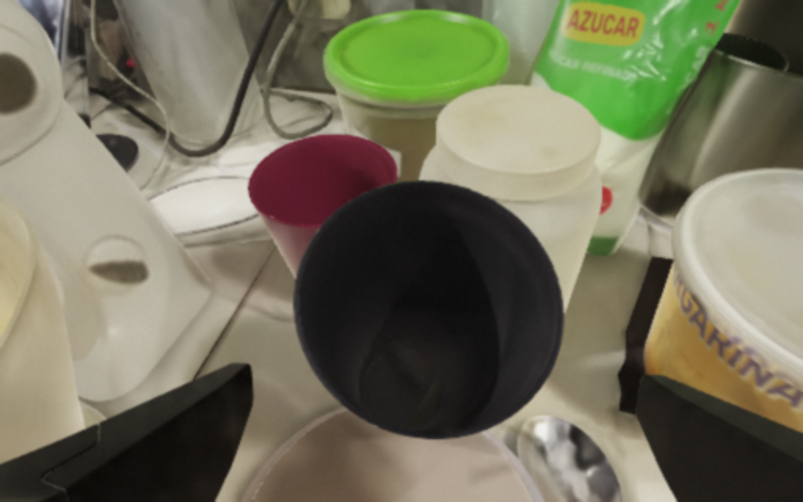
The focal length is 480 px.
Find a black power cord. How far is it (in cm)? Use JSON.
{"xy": [247, 72], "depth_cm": 42.9}
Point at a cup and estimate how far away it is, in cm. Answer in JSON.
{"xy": [427, 276], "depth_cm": 20.6}
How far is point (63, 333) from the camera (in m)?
0.206
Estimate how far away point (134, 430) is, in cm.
7.2
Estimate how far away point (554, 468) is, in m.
0.265
